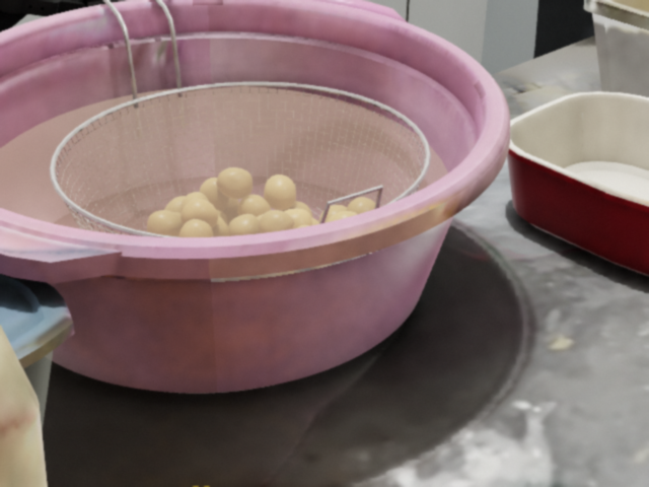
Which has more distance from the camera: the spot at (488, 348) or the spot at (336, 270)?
spot at (488, 348)

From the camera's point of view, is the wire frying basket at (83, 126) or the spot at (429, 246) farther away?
wire frying basket at (83, 126)

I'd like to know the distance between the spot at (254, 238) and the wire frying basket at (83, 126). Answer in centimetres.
27.7

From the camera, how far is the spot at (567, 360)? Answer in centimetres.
69.4

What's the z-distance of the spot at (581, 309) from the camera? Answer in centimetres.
74.4

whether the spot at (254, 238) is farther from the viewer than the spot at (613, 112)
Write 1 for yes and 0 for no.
0

